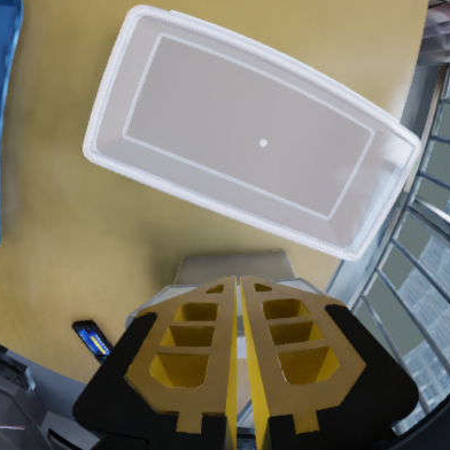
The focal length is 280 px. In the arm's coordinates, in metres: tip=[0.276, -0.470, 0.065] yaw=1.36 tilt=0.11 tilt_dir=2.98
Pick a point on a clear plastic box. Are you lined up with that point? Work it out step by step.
Clear plastic box: at (201, 77)
Where the gripper would land: (233, 212)
Offset right in the image ≈ -0.012 m
Offset up in the image ≈ 0.074 m
Image right, in the arm's axes = (cos(yaw), sin(yaw)) = (cos(1.36), sin(1.36)) = (0.209, 0.978)
Image up, in the arm's axes = (-sin(yaw), cos(yaw)) = (-0.978, 0.209)
Move = offset right × image right + offset up × image up = -0.012 × (0.209, 0.978) + 0.074 × (-0.978, 0.209) = (-0.075, 0.004) m
Target = tip + move = (0.276, -0.470) + (-0.075, 0.004) = (0.201, -0.466) m
Distance to move = √((-0.075)² + 0.004²) = 0.075 m
Lined up (within 0.02 m)? 0.075 ≥ 0.02, so no
